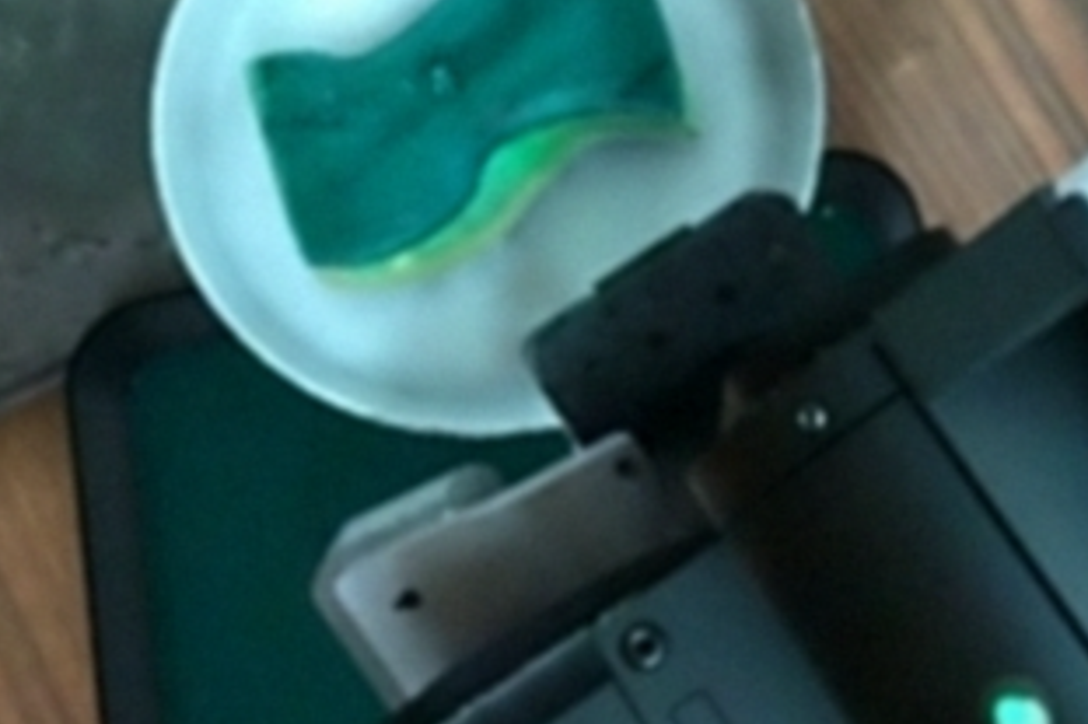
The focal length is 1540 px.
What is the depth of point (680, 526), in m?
0.305
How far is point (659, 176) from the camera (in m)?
0.446
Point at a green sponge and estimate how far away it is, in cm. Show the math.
Location: (488, 82)
Opposite edges: (280, 198), (660, 10)
Span in pixels = sqrt((660 - 280)^2 + (198 - 10)^2) = 424 px
True span: about 11.2 cm
Distance from the camera = focal length * true span / span in pixels = 1540 * 11.2 / 424 = 40.7 cm
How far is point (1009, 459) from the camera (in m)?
0.163
